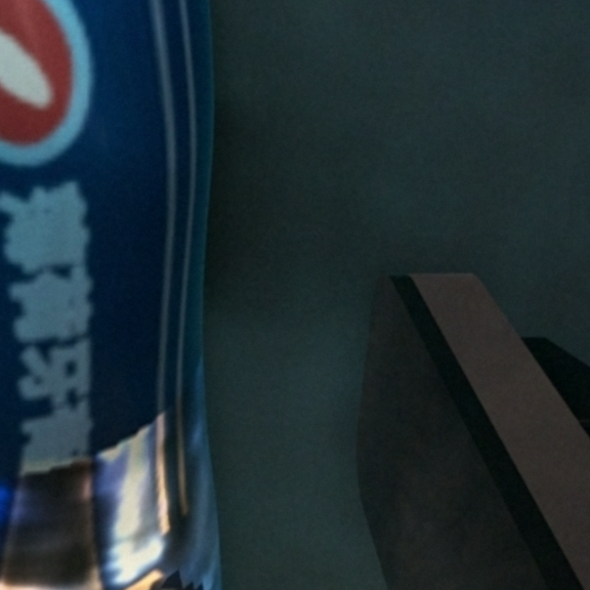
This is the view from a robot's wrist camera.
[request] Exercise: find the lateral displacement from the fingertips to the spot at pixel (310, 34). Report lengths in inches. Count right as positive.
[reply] +1.0
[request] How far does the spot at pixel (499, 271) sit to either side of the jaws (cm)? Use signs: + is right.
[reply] +4.8
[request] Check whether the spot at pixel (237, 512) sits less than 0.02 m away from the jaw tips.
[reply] no
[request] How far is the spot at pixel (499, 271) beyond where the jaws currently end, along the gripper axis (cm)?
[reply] 2.7
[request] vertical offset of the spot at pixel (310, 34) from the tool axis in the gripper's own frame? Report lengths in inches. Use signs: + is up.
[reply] +0.9
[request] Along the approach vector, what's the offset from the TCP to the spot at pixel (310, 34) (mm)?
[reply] 26
